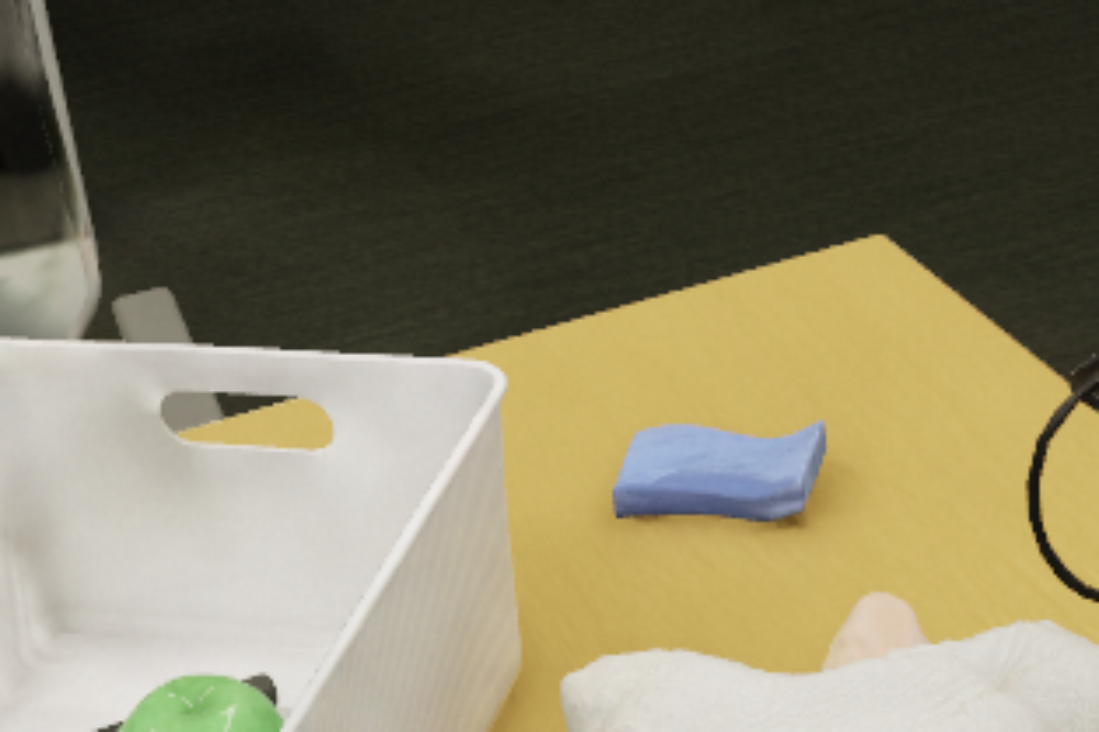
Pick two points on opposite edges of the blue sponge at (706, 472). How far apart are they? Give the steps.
Real size: about 10.7 cm
Endpoints: (619, 475), (818, 470)
Size in the image = sqrt((818 - 619)^2 + (475 - 470)^2) = 199 px
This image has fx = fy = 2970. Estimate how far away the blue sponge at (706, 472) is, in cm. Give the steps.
Distance from the camera = focal length * real size / size in the image = 2970 * 10.7 / 199 = 159.7 cm
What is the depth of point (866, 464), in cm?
161.2
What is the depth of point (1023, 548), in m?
1.53
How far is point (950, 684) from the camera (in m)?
1.27
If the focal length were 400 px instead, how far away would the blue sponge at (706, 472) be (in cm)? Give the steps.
Distance from the camera = focal length * real size / size in the image = 400 * 10.7 / 199 = 21.5 cm
